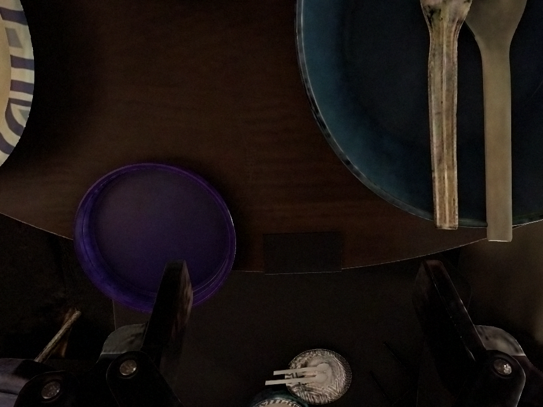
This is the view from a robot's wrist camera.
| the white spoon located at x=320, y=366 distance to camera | 1.05 metres |
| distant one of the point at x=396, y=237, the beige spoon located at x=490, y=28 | The point at x=396, y=237 |
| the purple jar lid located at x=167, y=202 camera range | 0.24 metres |
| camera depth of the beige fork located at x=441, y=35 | 0.18 metres |
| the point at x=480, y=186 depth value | 0.20 metres |
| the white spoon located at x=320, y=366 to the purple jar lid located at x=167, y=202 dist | 0.95 metres |
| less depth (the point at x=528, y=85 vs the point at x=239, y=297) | The point at x=528, y=85 |
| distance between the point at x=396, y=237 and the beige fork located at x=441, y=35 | 0.12 metres |
